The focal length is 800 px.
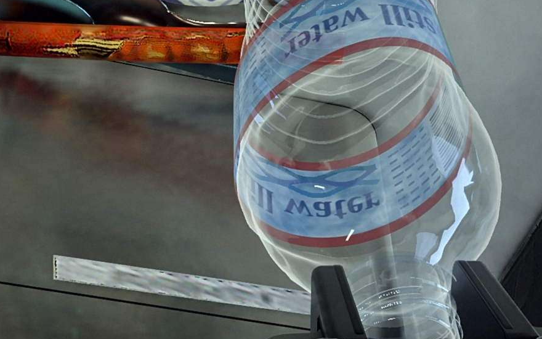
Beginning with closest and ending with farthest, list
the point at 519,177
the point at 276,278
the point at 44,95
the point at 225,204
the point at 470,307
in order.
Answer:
the point at 470,307 < the point at 276,278 < the point at 225,204 < the point at 44,95 < the point at 519,177

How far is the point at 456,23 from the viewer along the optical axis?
431 millimetres

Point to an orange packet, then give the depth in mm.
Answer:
(193,49), 404 mm

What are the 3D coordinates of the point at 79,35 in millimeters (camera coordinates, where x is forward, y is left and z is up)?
(397, 96, 67)

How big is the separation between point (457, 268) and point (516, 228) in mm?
386

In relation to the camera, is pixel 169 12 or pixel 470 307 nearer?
pixel 470 307

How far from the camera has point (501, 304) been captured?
15.1 centimetres

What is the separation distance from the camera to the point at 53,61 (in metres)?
0.424

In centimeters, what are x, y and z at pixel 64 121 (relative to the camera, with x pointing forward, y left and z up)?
(39.0, 10.2, 2.4)

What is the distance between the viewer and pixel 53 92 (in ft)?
1.329

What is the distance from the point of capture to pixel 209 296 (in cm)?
33.3

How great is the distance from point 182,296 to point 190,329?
0.056ft

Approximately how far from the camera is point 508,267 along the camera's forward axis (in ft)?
1.815

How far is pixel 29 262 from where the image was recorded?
322 millimetres

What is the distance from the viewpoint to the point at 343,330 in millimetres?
140

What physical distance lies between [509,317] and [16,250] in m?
0.232

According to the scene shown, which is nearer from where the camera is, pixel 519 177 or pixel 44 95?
pixel 44 95

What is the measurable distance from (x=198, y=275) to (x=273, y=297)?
0.110 feet
